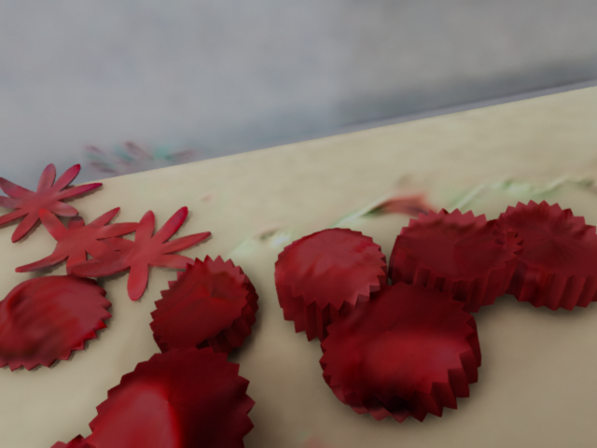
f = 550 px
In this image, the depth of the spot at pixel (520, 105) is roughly 34 cm.
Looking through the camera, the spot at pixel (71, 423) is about 20 cm away.
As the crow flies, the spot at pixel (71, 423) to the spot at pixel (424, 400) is 12 cm.
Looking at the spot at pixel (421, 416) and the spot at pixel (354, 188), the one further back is the spot at pixel (354, 188).
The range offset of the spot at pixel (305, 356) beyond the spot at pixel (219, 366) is 5 cm.
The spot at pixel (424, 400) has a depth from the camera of 18 cm.
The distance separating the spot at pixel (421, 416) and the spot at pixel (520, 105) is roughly 23 cm.
